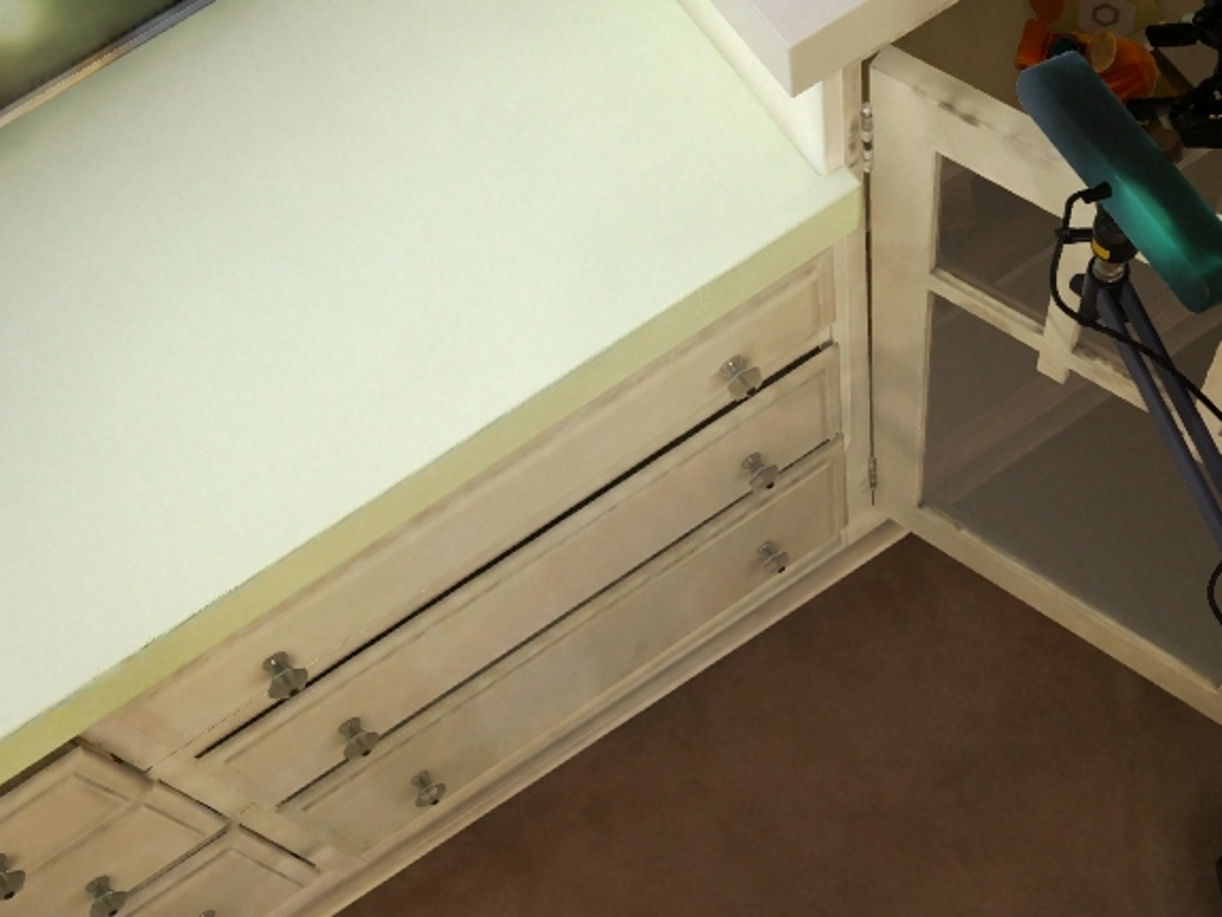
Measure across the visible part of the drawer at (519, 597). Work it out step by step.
Real size ≈ 64.7 cm
Opposite edges: (231, 788), (839, 386)
Size in pixels = sqrt((839 - 231)^2 + (788 - 386)^2) = 729 px
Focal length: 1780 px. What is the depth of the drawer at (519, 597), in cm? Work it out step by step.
Depth = focal length * real size / size in pixels = 1780 * 64.7 / 729 = 158.0 cm
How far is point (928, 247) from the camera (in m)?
1.406
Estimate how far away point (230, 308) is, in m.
1.324
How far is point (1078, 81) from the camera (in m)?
0.968
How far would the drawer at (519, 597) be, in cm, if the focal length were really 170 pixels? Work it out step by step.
Depth = focal length * real size / size in pixels = 170 * 64.7 / 729 = 15.1 cm
